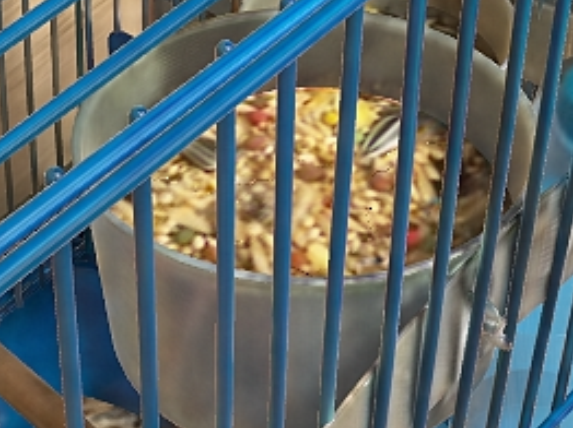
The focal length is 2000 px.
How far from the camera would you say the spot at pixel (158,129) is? ~9.5 inches
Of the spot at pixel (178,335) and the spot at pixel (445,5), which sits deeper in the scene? The spot at pixel (445,5)
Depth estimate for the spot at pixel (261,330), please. ~14.1 inches
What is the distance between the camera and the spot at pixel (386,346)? ~13.2 inches
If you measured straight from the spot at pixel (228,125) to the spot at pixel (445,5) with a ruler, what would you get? ~17.0 inches
